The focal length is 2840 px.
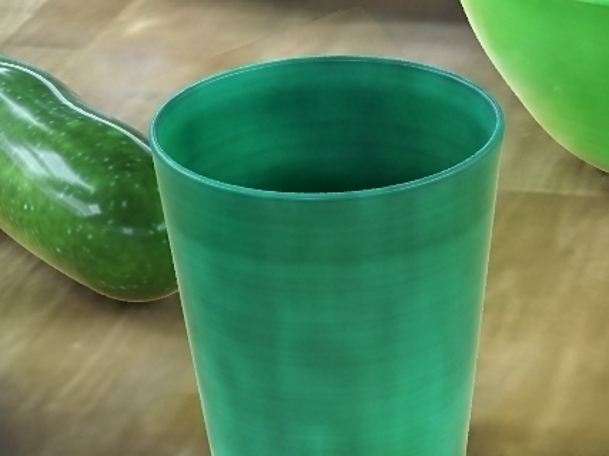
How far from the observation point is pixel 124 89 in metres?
0.837

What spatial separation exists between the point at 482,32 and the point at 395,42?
0.116m

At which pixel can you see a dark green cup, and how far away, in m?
(273, 173), 0.636 m

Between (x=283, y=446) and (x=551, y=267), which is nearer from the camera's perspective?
(x=283, y=446)

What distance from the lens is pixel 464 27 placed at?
2.856 feet

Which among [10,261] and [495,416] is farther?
[10,261]

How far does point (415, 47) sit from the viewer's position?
0.857m

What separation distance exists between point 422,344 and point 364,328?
15 millimetres

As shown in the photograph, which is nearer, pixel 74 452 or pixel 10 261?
pixel 74 452

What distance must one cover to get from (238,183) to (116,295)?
0.264ft

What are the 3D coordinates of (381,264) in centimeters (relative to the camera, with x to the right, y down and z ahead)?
(1.6, 0.7, 57.4)

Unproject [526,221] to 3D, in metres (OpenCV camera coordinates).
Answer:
(0.058, -0.002, 0.744)

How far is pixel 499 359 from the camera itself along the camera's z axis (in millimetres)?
675

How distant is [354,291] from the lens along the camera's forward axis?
1.891ft

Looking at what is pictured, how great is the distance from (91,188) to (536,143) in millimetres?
151

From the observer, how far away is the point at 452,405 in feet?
1.990

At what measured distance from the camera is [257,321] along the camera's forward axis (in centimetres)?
58.4

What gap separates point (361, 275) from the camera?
575mm
